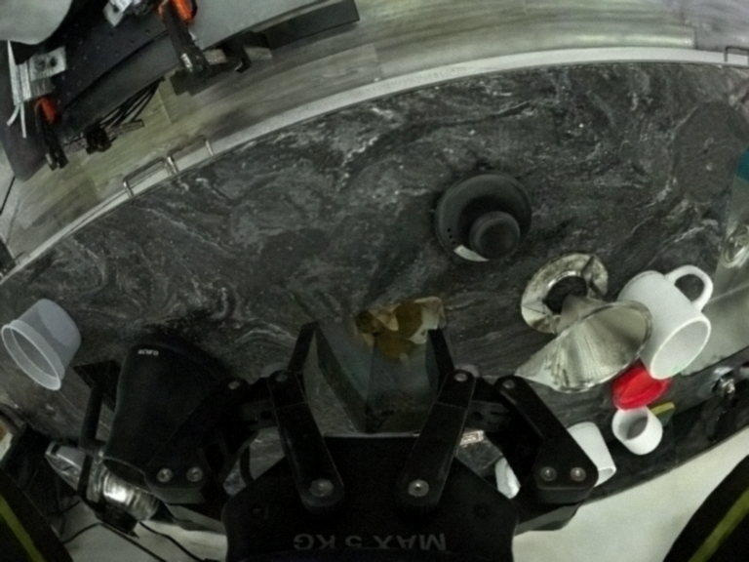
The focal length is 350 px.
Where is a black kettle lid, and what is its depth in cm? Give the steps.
Position in the image: (484, 211)
Opposite edges: (450, 183), (516, 249)
Span in the image = sqrt((516 - 450)^2 + (249 - 183)^2) = 93 px
True span: about 6.8 cm
Depth = focal length * true span / span in the image = 350 * 6.8 / 93 = 25.6 cm
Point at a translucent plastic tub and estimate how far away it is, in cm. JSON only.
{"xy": [46, 344], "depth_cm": 30.4}
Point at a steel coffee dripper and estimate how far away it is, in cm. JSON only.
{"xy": [588, 332], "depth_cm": 29.8}
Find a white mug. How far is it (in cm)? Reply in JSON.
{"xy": [664, 348], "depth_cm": 29.0}
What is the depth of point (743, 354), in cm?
39.3
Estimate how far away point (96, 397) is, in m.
0.344
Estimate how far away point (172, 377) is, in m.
0.328
